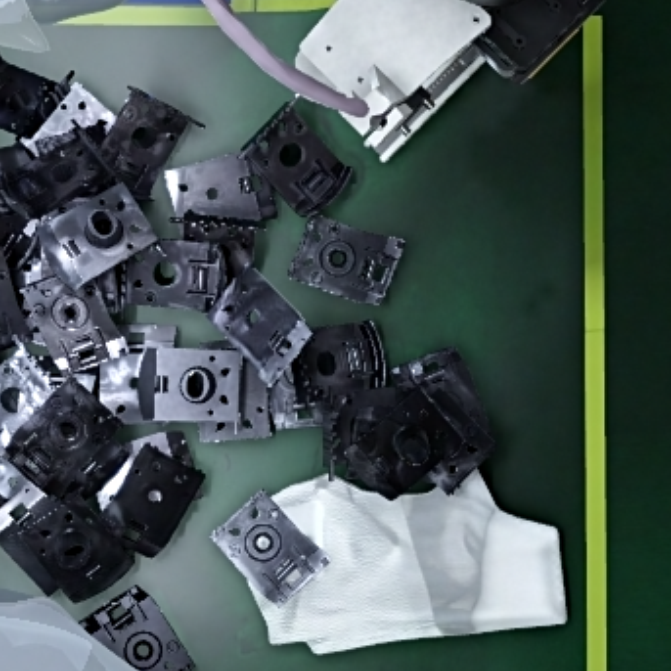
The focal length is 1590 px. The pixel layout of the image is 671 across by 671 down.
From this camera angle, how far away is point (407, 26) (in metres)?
0.689

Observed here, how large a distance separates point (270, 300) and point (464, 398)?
119mm

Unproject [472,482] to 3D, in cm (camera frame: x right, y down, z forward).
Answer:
(7.2, 7.6, 83.6)

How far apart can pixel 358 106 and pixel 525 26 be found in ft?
0.283

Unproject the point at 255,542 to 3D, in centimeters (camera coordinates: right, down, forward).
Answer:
(-4.2, 10.8, 84.7)

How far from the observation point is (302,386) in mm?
818

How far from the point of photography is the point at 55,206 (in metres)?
0.813

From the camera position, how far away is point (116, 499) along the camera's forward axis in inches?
32.99

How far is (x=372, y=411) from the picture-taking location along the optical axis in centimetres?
83.3

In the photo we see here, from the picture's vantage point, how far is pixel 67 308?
83.8cm

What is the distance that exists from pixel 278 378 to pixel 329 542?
0.090 metres

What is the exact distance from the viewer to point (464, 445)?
832 mm

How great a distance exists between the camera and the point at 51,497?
2.669 ft

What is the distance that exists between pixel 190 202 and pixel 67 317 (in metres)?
0.089
